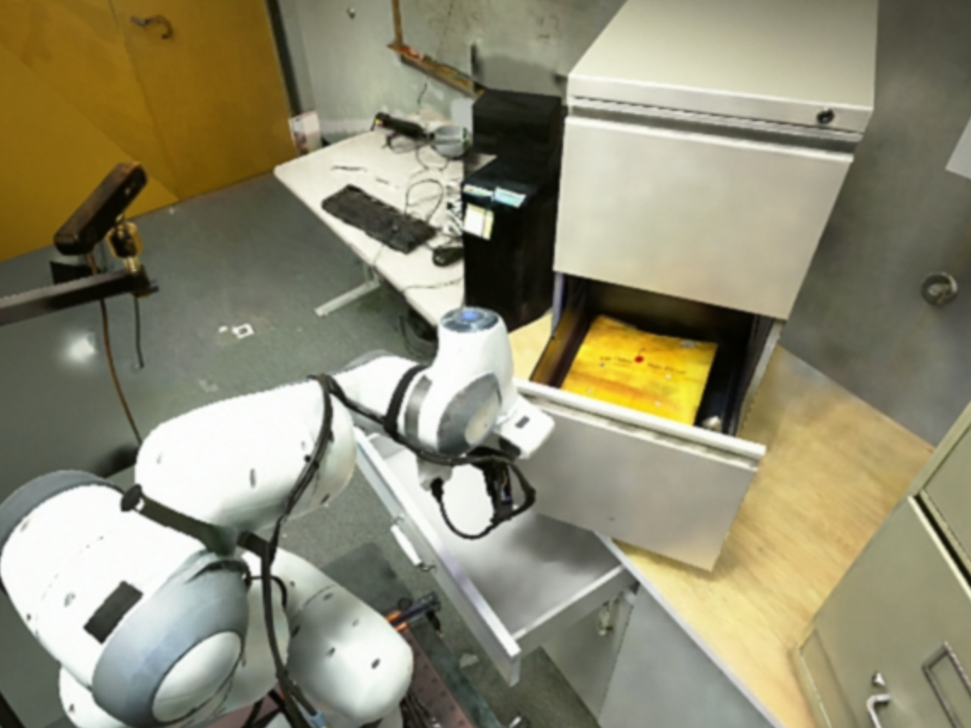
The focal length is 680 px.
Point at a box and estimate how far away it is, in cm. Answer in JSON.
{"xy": [529, 118], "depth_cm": 159.0}
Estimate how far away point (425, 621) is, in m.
1.168
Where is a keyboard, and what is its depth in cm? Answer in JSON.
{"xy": [357, 210], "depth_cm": 229.8}
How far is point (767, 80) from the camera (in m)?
0.889
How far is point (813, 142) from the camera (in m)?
0.883
